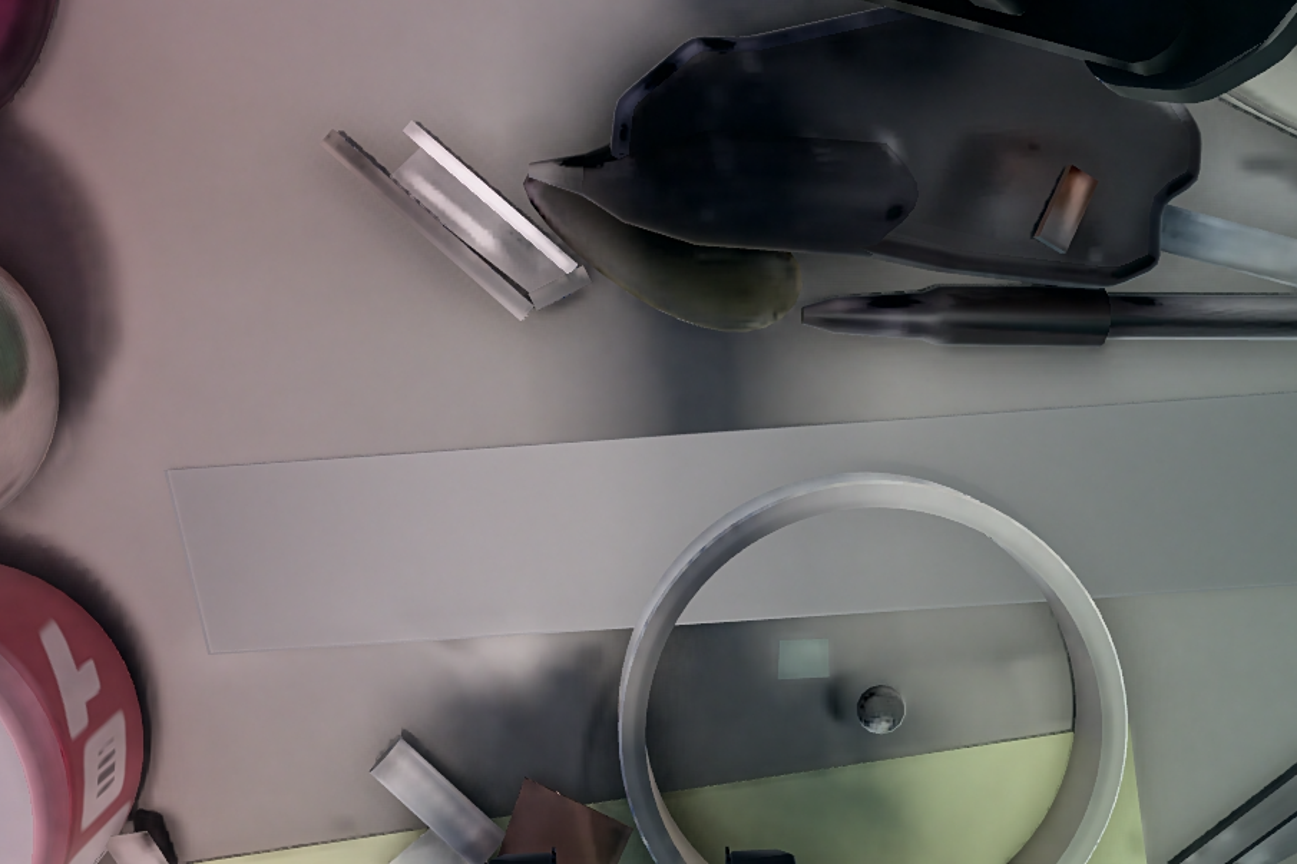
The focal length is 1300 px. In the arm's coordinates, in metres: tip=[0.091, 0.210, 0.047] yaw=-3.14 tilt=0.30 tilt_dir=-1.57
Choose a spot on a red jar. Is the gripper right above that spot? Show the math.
Red jar: pixel (79, 662)
Going straight down, the gripper lands at: (635, 762)
Gap right in the image ~ -0.092 m
Gap up in the image ~ 0.020 m
Image right, in the arm's axes = (cos(yaw), sin(yaw)) = (cos(-3.14), sin(-3.14)) = (-1.000, -0.002)
Image up, in the arm's axes = (-sin(yaw), cos(yaw)) = (0.002, -1.000)
Move = gap right * image right + gap up * image up = -0.092 * (-1.000, -0.002) + 0.020 * (0.002, -1.000) = (0.092, -0.020) m
New position = tip + move = (0.091, 0.210) + (0.092, -0.020) = (0.183, 0.190) m
Length of the move = sqrt(0.092**2 + (-0.020)**2) = 0.094 m
Lined up (within 0.02 m)? 0.094 >= 0.02, so no
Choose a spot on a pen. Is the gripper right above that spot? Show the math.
Pen: pixel (1069, 314)
Going straight down, the gripper lands at: (635, 762)
Gap right in the image ~ 0.076 m
Gap up in the image ~ 0.074 m
Image right, in the arm's axes = (cos(yaw), sin(yaw)) = (cos(-3.14), sin(-3.14)) = (-1.000, -0.002)
Image up, in the arm's axes = (-sin(yaw), cos(yaw)) = (0.002, -1.000)
Move = gap right * image right + gap up * image up = 0.076 * (-1.000, -0.002) + 0.074 * (0.002, -1.000) = (-0.076, -0.074) m
New position = tip + move = (0.091, 0.210) + (-0.076, -0.074) = (0.015, 0.136) m
Length of the move = sqrt((-0.076)**2 + (-0.074)**2) = 0.106 m
Lined up (within 0.02 m)? 0.106 >= 0.02, so no
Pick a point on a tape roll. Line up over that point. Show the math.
Tape roll: pixel (1068, 813)
Going straight down, the gripper lands at: (635, 762)
Gap right in the image ~ 0.076 m
Gap up in the image ~ -0.013 m
Image right, in the arm's axes = (cos(yaw), sin(yaw)) = (cos(-3.14), sin(-3.14)) = (-1.000, -0.002)
Image up, in the arm's axes = (-sin(yaw), cos(yaw)) = (0.002, -1.000)
Move = gap right * image right + gap up * image up = 0.076 * (-1.000, -0.002) + (-0.013) * (0.002, -1.000) = (-0.076, 0.013) m
New position = tip + move = (0.091, 0.210) + (-0.076, 0.013) = (0.015, 0.223) m
Length of the move = sqrt((-0.076)**2 + 0.013**2) = 0.077 m
Lined up before moving (within 0.02 m)? 0.077 >= 0.02, so no
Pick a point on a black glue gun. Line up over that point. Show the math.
Black glue gun: pixel (786, 165)
Going straight down, the gripper lands at: (635, 762)
Gap right in the image ~ 0.026 m
Gap up in the image ~ 0.099 m
Image right, in the arm's axes = (cos(yaw), sin(yaw)) = (cos(-3.14), sin(-3.14)) = (-1.000, -0.002)
Image up, in the arm's axes = (-sin(yaw), cos(yaw)) = (0.002, -1.000)
Move = gap right * image right + gap up * image up = 0.026 * (-1.000, -0.002) + 0.099 * (0.002, -1.000) = (-0.026, -0.099) m
New position = tip + move = (0.091, 0.210) + (-0.026, -0.099) = (0.065, 0.111) m
Length of the move = sqrt((-0.026)**2 + (-0.099)**2) = 0.102 m
Lined up before moving (within 0.02 m)? 0.102 >= 0.02, so no
